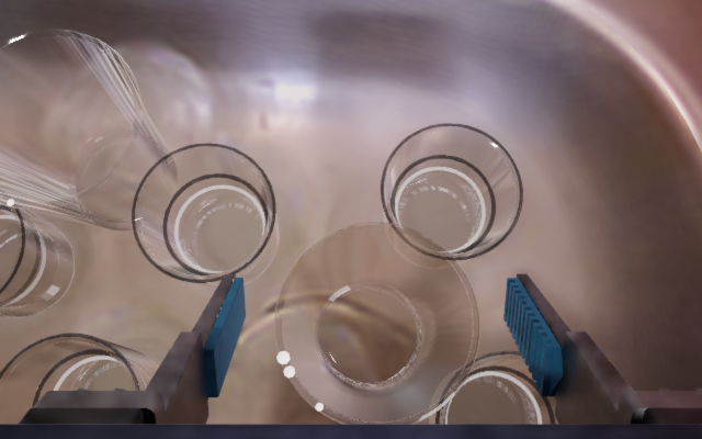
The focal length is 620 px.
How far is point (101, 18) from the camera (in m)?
0.302
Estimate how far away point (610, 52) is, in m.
0.255
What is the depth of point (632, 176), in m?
0.269
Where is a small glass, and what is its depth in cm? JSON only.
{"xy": [219, 214], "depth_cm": 29.8}
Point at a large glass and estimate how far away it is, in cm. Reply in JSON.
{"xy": [386, 322], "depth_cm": 28.7}
